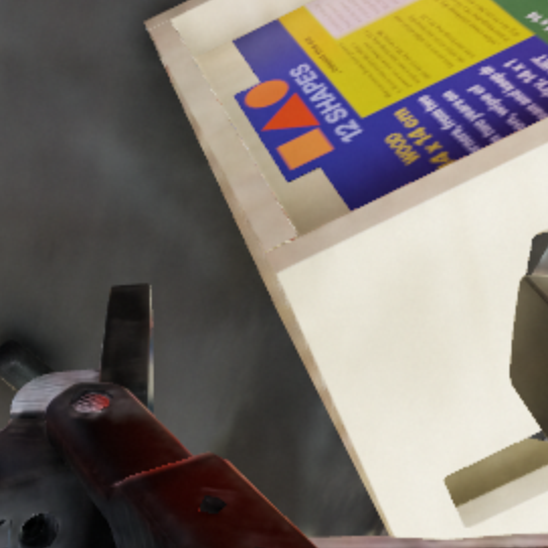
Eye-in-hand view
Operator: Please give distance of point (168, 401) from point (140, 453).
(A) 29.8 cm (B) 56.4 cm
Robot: (A)
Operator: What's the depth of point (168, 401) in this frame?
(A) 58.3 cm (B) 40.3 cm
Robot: (B)
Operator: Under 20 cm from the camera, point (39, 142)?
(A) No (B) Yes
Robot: (A)
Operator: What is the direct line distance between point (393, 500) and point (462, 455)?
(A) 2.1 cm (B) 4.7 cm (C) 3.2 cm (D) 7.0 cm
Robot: (A)
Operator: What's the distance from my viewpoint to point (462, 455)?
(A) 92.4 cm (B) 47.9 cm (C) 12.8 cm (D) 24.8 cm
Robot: (D)
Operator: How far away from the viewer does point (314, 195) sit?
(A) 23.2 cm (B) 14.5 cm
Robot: (A)
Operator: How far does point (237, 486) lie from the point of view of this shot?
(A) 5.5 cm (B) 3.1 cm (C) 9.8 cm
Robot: (C)
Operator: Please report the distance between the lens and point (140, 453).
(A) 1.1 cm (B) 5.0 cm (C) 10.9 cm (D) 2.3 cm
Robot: (C)
